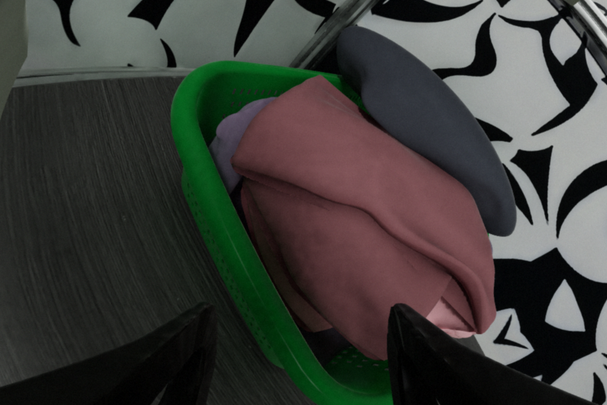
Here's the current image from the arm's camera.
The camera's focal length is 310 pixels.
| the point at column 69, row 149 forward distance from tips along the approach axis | 0.116 m |
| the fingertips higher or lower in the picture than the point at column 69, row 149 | Lower |
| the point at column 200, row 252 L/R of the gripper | Left |
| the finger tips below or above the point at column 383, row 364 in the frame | Above |
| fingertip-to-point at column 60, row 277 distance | 0.171 m |
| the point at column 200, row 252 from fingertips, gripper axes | Left by 0.085 m, down by 0.055 m and forward by 0.126 m |
